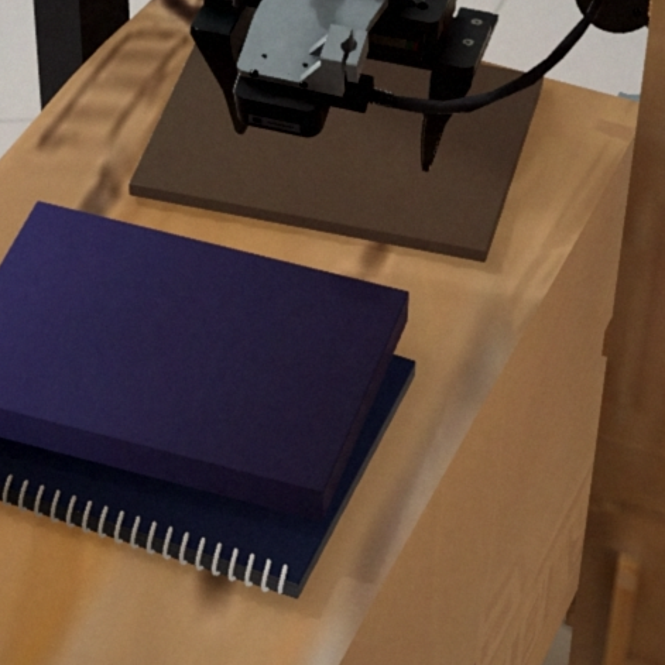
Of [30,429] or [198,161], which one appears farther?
[198,161]

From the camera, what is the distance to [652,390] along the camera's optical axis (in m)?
1.572

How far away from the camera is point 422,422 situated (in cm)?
137.9

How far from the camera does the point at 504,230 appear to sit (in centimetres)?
147.2

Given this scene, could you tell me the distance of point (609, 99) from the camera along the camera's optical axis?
154.7 centimetres

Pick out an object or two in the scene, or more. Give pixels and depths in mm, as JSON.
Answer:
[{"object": "dark blue block", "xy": [215, 396], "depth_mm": 1338}, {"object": "dark blue stationery", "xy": [13, 468], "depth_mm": 1333}]

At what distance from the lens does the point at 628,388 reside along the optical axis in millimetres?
1579

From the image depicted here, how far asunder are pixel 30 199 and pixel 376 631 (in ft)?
1.053

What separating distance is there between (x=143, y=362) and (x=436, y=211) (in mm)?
202

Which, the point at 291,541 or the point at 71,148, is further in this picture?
the point at 71,148

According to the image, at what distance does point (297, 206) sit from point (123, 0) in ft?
1.006

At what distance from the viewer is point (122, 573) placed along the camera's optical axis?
51.34 inches

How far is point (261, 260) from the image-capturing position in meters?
1.403

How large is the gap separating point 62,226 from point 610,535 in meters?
0.434

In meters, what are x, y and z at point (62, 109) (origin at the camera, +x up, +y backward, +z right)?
(0.123, -1.533, -0.149)

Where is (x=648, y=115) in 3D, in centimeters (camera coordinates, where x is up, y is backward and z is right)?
(11.2, -143.7, 16.4)

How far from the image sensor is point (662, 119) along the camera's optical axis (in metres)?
1.435
